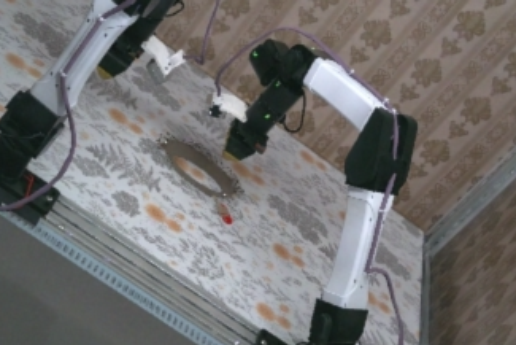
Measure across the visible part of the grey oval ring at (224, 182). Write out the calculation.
True size ~ 18.5 cm
Opposite edges: (160, 135), (234, 195)
Size in the image = sqrt((234 - 160)**2 + (195 - 135)**2) = 95 px
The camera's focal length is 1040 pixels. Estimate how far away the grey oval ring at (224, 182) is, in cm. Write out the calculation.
Depth = focal length * true size / size in the image = 1040 * 18.5 / 95 = 202.5 cm
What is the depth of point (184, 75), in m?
2.25
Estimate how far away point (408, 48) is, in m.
2.24
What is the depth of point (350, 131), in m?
2.37
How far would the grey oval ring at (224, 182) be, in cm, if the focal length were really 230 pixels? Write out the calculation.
Depth = focal length * true size / size in the image = 230 * 18.5 / 95 = 44.8 cm
